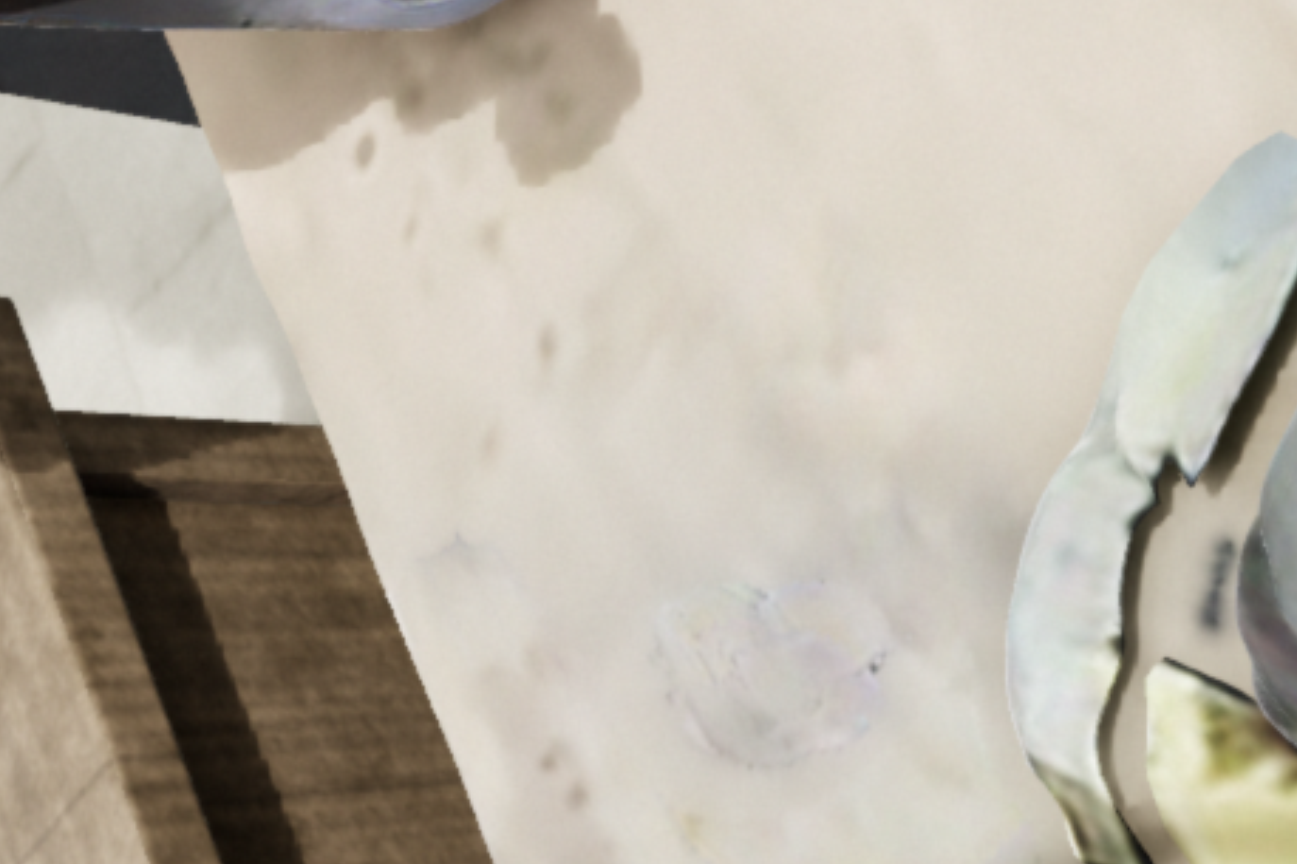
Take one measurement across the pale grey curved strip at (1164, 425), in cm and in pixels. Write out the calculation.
Actual span ≈ 6.5 cm
Edge pixels: (1061, 811), (1237, 156)
Span in the image = √((1237 - 1061)² + (811 - 156)²) = 678 px
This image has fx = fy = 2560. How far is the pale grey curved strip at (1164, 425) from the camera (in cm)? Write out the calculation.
Depth = focal length × actual span / span in the image = 2560 × 6.5 / 678 = 24.5 cm
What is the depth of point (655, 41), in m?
0.30
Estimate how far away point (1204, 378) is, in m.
0.24
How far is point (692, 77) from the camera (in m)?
0.30
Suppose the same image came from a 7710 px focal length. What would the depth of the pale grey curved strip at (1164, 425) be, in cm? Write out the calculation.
Depth = focal length × actual span / span in the image = 7710 × 6.5 / 678 = 73.9 cm
